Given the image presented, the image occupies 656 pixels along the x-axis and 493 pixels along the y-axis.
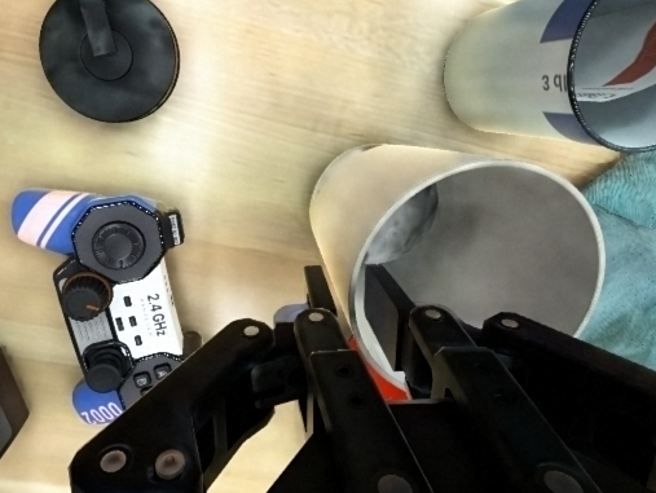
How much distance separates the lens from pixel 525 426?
0.084 metres

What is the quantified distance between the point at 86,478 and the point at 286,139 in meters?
0.210

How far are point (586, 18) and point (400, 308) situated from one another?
130mm

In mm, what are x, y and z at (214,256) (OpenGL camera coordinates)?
(-79, -4, -265)

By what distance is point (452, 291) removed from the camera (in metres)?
0.247

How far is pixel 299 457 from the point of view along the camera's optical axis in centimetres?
8.2

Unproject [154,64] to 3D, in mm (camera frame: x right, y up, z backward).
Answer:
(-94, 96, -201)

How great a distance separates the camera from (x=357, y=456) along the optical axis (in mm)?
73

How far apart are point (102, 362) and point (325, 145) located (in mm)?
175

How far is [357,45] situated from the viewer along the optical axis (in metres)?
0.242

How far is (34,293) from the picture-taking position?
242mm

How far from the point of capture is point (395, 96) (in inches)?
10.17

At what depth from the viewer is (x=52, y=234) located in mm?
202

